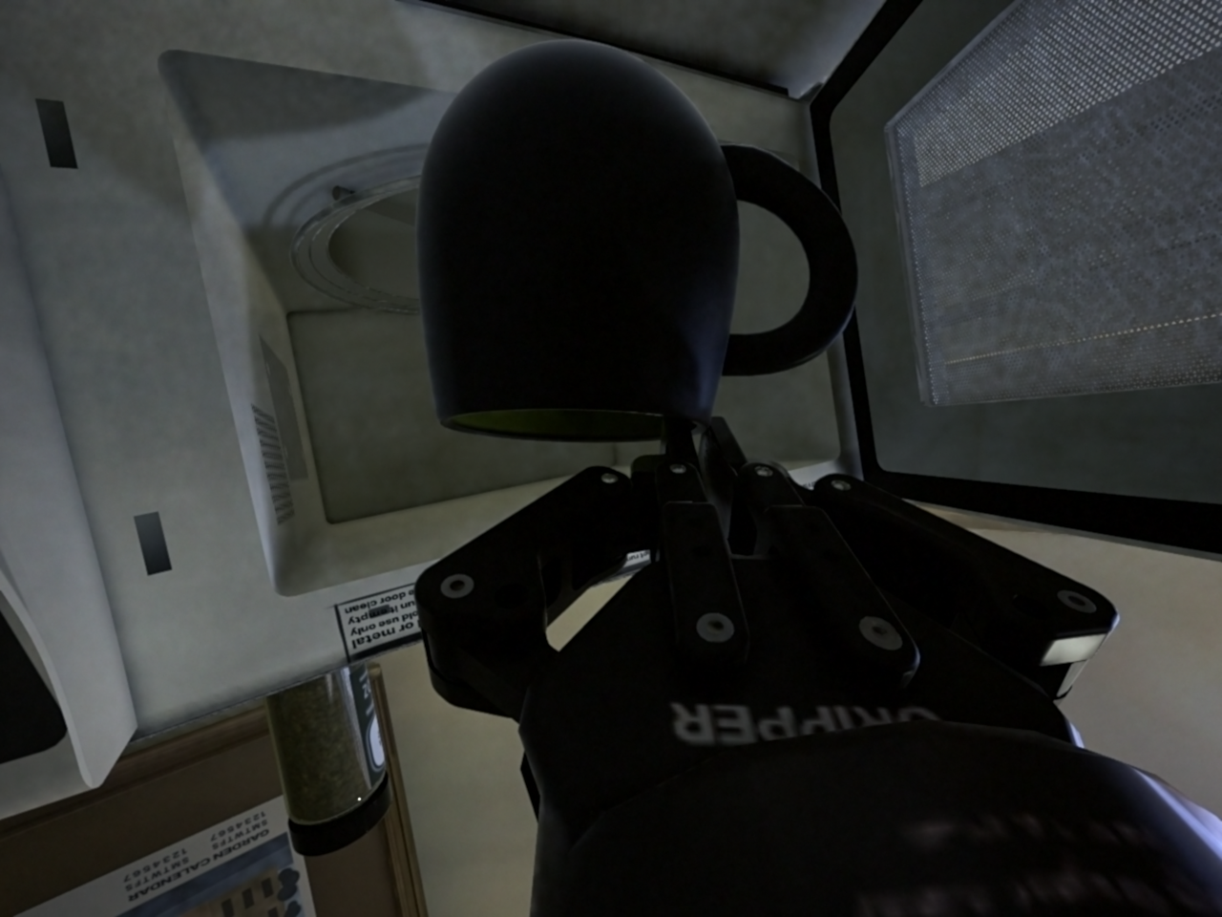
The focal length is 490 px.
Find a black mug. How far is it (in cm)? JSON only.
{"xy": [566, 223], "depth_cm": 11.5}
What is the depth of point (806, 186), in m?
0.15
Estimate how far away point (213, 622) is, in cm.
18.5
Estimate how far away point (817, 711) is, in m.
0.07
